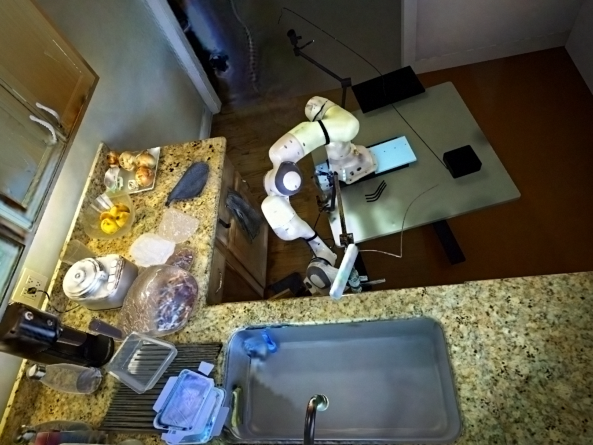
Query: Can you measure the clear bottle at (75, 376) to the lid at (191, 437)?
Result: Around 0.46 m.
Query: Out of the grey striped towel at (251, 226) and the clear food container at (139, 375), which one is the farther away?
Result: Probably the grey striped towel.
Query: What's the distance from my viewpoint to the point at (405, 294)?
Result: Its depth is about 1.29 m.
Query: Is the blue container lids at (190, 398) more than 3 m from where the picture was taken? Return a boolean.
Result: False
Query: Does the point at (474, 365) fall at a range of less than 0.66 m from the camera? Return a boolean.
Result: False
